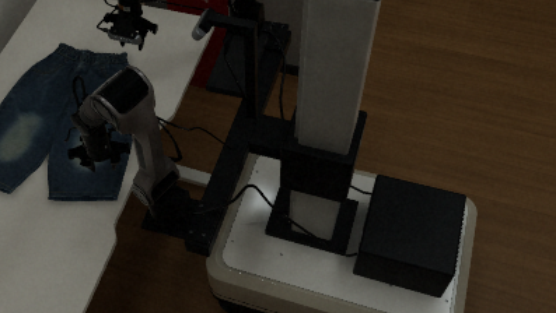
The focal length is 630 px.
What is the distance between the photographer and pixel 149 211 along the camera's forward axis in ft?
4.69

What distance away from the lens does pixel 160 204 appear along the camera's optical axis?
4.421 feet

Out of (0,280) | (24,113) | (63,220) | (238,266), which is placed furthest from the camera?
(238,266)

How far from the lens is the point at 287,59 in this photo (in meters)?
2.75

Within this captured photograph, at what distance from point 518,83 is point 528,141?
1.013ft

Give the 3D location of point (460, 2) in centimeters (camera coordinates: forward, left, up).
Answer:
(307.7, -85.0, 72.8)

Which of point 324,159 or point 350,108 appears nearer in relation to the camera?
point 350,108

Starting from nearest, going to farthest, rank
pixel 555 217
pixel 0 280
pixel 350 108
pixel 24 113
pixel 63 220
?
pixel 350 108 < pixel 0 280 < pixel 63 220 < pixel 24 113 < pixel 555 217

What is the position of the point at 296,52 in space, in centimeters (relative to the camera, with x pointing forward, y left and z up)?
(269.9, -7.4, 44.3)

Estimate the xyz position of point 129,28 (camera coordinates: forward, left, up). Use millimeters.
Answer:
(1570, 377, 326)

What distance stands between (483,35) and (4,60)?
2087 millimetres

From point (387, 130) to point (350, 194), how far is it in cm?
72.7

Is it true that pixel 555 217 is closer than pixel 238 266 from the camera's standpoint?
No

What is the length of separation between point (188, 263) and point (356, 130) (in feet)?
3.34

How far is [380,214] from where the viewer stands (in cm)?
177.2

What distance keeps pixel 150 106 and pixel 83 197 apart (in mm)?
578

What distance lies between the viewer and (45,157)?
1.65 meters

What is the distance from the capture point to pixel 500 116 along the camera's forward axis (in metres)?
2.69

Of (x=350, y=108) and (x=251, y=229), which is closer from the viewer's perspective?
(x=350, y=108)

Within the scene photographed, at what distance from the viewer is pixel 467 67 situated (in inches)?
111.92

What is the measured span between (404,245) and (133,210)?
112.7 centimetres

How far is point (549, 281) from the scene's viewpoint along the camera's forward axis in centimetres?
228.3

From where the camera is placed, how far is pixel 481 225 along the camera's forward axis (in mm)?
2402
